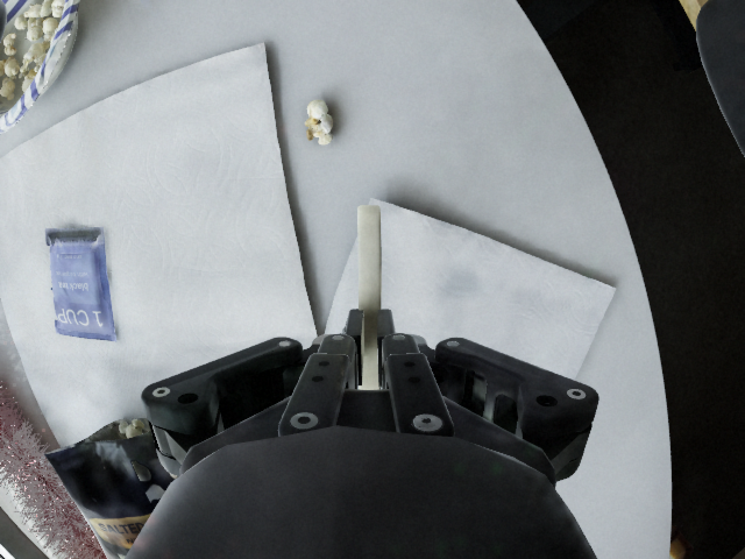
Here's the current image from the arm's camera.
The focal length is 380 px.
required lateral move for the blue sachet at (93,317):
left
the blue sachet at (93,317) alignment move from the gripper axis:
19.7 cm left; 1.3 cm down
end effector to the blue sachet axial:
3.6 cm
